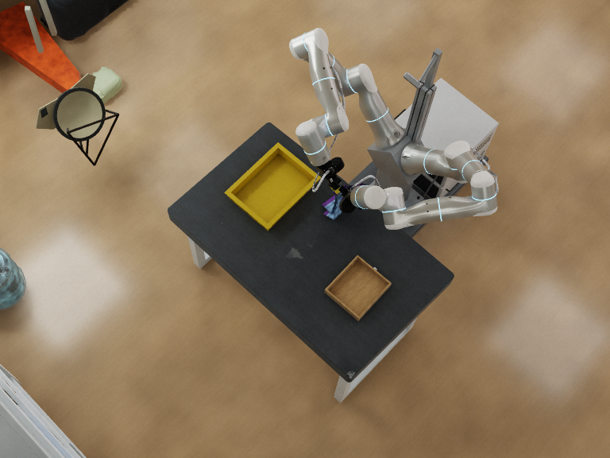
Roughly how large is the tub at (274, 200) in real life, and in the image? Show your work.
Physical span ≈ 38.4 cm
Edge pixels: (245, 212), (299, 159)
Apparent span = √((299 − 245)² + (212 − 159)²) = 76 px
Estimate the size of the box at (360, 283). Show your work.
Physical span ≈ 25.0 cm
Edge pixels: (340, 306), (375, 268)
Apparent span = √((375 − 340)² + (306 − 268)²) = 52 px
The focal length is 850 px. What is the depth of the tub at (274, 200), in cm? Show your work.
Depth = focal length × physical span ÷ apparent span = 850 × 38.4 ÷ 76 = 429.5 cm
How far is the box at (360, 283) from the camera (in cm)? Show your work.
Depth = focal length × physical span ÷ apparent span = 850 × 25.0 ÷ 52 = 408.7 cm
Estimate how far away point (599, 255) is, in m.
4.915
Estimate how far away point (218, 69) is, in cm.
535.0
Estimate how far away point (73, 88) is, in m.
4.443
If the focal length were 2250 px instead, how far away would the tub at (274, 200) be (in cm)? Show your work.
Depth = focal length × physical span ÷ apparent span = 2250 × 38.4 ÷ 76 = 1136.8 cm
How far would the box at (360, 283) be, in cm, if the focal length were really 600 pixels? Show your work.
Depth = focal length × physical span ÷ apparent span = 600 × 25.0 ÷ 52 = 288.5 cm
